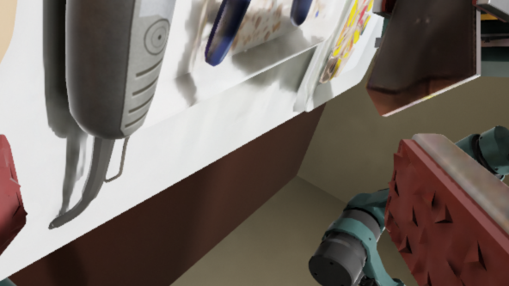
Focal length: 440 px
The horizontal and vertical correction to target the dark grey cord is 0.08 m left and 0.08 m down.
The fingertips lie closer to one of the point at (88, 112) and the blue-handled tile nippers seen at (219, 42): the point at (88, 112).
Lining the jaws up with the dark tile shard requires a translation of 0.10 m right and 0.00 m up.
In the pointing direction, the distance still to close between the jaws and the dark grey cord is 0.16 m.
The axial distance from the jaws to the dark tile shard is 0.15 m.
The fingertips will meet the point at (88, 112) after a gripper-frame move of 0.07 m left, 0.03 m down and 0.14 m forward.
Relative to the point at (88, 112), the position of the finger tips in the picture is lower.
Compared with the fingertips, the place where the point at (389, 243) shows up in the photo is lower.
